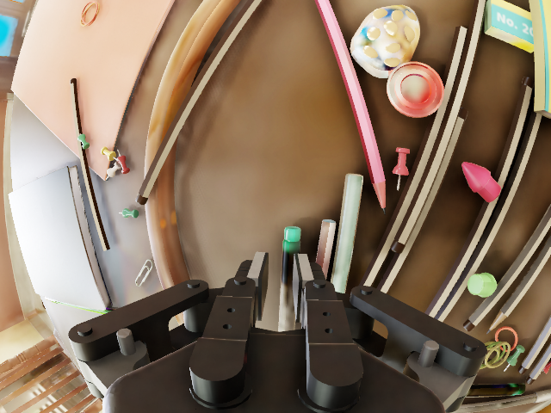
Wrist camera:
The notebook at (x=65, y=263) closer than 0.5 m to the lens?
Yes
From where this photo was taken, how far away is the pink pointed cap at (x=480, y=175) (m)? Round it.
0.12 m
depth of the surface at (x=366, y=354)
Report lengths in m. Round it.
0.07 m
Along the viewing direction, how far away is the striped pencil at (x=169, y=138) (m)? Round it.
0.16 m
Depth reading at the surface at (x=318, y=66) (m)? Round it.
0.15 m
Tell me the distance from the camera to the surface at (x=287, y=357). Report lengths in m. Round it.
0.07 m
